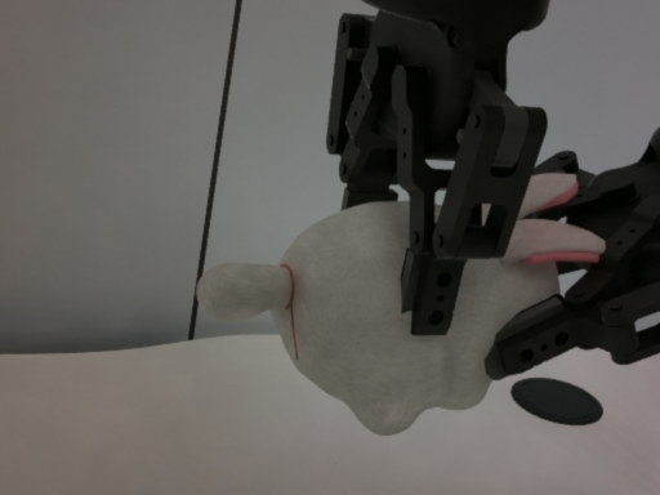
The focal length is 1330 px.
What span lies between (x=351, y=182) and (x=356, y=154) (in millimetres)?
15

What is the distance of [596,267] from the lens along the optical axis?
541 mm

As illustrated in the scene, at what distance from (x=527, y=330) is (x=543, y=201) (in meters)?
0.058

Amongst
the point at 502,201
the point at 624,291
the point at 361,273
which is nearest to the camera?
the point at 502,201

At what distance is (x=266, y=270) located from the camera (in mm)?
509

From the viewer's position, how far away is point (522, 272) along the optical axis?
1.756ft

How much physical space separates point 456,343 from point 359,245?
0.054 metres

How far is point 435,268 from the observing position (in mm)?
490

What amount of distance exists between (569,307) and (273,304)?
0.118 meters

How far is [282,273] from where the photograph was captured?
51.2 centimetres

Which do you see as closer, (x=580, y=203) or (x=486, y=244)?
(x=486, y=244)

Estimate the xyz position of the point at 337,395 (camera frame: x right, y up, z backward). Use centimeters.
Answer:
(0.3, -5.8, -52.3)

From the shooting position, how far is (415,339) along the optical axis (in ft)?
1.658

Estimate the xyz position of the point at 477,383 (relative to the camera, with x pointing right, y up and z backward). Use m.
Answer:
(0.059, -0.055, -0.537)

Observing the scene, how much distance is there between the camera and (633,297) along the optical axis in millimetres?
519

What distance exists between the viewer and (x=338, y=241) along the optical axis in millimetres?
511

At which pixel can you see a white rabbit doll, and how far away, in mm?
[334,347], 508 mm
